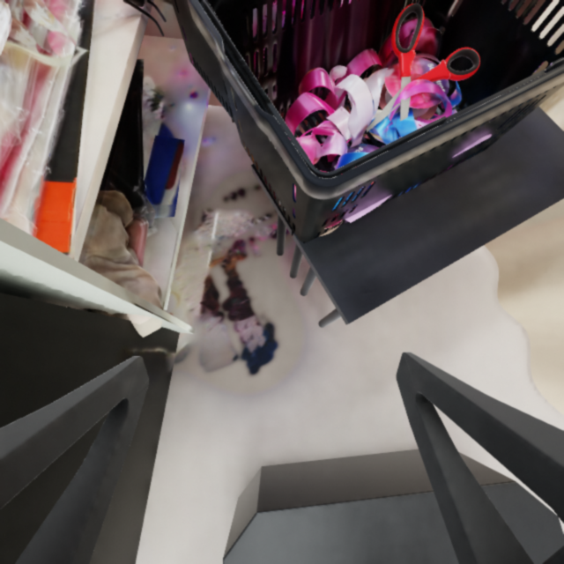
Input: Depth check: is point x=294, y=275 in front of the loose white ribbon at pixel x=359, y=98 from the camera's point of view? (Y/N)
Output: N
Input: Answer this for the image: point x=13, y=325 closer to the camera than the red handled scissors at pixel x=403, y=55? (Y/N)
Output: Y
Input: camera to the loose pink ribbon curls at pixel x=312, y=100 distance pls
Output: 0.426 meters
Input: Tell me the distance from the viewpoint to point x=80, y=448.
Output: 0.416 meters
